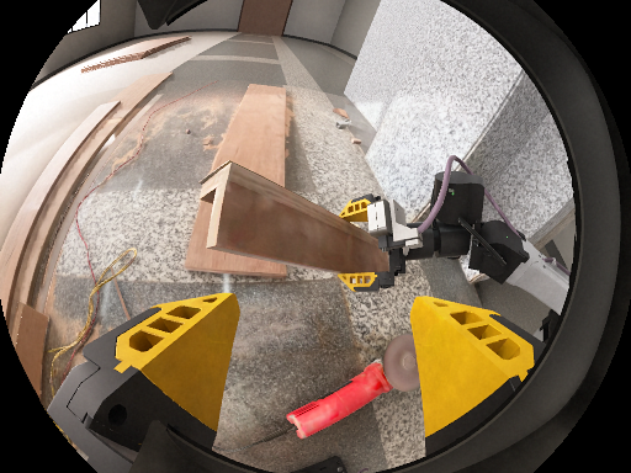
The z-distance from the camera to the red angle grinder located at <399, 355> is 39.0 centimetres.
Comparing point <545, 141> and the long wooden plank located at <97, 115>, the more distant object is the long wooden plank located at <97, 115>.
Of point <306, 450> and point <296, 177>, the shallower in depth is point <306, 450>.
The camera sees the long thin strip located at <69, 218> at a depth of 40.5 centimetres.
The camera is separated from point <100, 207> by 47.6 centimetres.
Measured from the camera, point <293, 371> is 41.4 centimetres away.
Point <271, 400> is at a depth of 36.2 centimetres.
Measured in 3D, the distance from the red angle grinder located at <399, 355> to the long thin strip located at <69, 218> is 104.0 centimetres.
